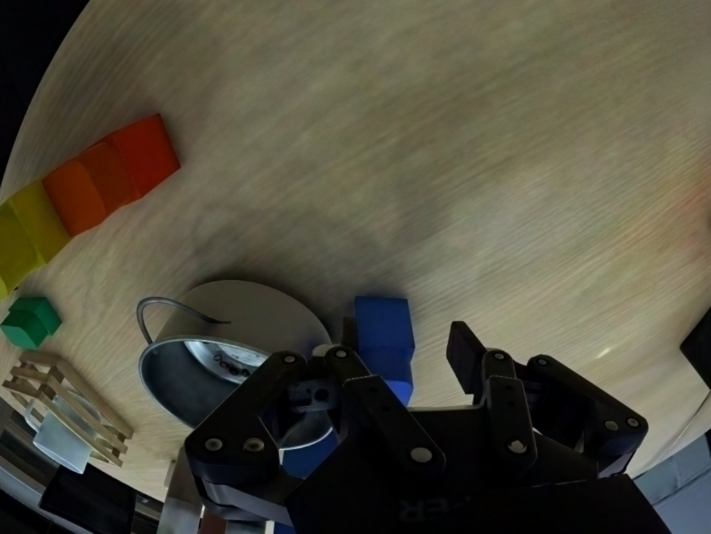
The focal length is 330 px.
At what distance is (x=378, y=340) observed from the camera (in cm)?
16.3

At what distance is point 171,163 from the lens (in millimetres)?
136

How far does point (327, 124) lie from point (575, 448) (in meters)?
0.161

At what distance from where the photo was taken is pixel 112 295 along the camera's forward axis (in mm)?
196

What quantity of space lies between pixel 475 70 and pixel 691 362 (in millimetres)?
389

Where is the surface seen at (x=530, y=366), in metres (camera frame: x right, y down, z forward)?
(0.070, 0.040, 0.114)

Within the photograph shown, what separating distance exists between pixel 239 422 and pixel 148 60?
157mm

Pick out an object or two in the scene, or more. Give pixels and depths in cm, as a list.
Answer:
- green toy (26, 327): 17.5 cm
- wooden crate (36, 367): 27.3 cm

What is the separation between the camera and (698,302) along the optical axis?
200 millimetres

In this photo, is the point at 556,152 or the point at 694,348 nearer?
the point at 556,152

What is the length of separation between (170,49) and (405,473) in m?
0.179

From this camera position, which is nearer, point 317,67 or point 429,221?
point 317,67

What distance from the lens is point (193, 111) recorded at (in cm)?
12.9

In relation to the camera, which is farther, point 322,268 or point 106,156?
point 322,268

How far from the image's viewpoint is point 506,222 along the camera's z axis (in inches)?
6.34

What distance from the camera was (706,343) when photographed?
0.660 ft

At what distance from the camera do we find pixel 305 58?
4.63 inches

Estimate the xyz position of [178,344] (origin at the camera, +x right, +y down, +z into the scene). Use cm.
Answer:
(-12.6, 5.5, 20.6)
